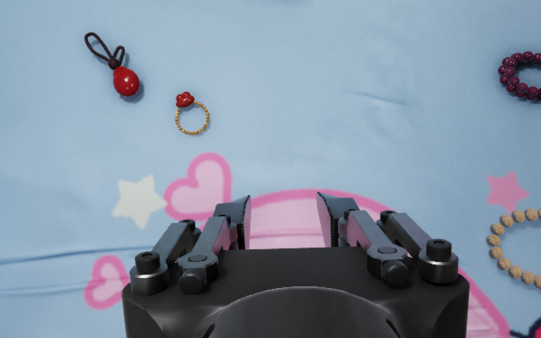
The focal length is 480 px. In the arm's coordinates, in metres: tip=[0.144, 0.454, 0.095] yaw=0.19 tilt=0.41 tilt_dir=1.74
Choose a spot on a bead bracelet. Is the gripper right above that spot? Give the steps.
Bead bracelet: pixel (498, 230)
Spot straight below the gripper: (282, 209)
Gap right in the image ≈ 0.128 m
Gap up in the image ≈ -0.019 m
Image right, in the arm's axes = (cos(yaw), sin(yaw)) = (cos(0.19), sin(0.19)) = (0.982, 0.189)
Image up, in the arm's axes = (-sin(yaw), cos(yaw)) = (-0.189, 0.982)
Move = gap right * image right + gap up * image up = 0.128 * (0.982, 0.189) + (-0.019) * (-0.189, 0.982) = (0.129, 0.006) m
Target = tip + move = (0.144, 0.454) + (0.129, 0.006) = (0.273, 0.460) m
Length of the move = sqrt(0.129^2 + 0.006^2) = 0.129 m
Lined up (within 0.02 m)? 0.129 >= 0.02, so no
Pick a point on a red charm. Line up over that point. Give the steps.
Red charm: pixel (121, 77)
Spot straight below the gripper: (282, 209)
Gap right in the image ≈ -0.097 m
Gap up in the image ≈ 0.086 m
Image right, in the arm's axes = (cos(yaw), sin(yaw)) = (cos(0.19), sin(0.19)) = (0.982, 0.189)
Image up, in the arm's axes = (-sin(yaw), cos(yaw)) = (-0.189, 0.982)
Move = gap right * image right + gap up * image up = -0.097 * (0.982, 0.189) + 0.086 * (-0.189, 0.982) = (-0.112, 0.066) m
Target = tip + move = (0.144, 0.454) + (-0.112, 0.066) = (0.032, 0.520) m
Length of the move = sqrt((-0.112)^2 + 0.066^2) = 0.130 m
Already lined up (within 0.02 m)? 0.130 >= 0.02, so no
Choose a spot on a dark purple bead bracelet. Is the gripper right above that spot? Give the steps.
Dark purple bead bracelet: pixel (527, 56)
Spot straight below the gripper: (282, 209)
Gap right in the image ≈ 0.159 m
Gap up in the image ≈ 0.087 m
Image right, in the arm's axes = (cos(yaw), sin(yaw)) = (cos(0.19), sin(0.19)) = (0.982, 0.189)
Image up, in the arm's axes = (-sin(yaw), cos(yaw)) = (-0.189, 0.982)
Move = gap right * image right + gap up * image up = 0.159 * (0.982, 0.189) + 0.087 * (-0.189, 0.982) = (0.140, 0.115) m
Target = tip + move = (0.144, 0.454) + (0.140, 0.115) = (0.284, 0.569) m
Length of the move = sqrt(0.140^2 + 0.115^2) = 0.181 m
Lined up (within 0.02 m)? 0.181 >= 0.02, so no
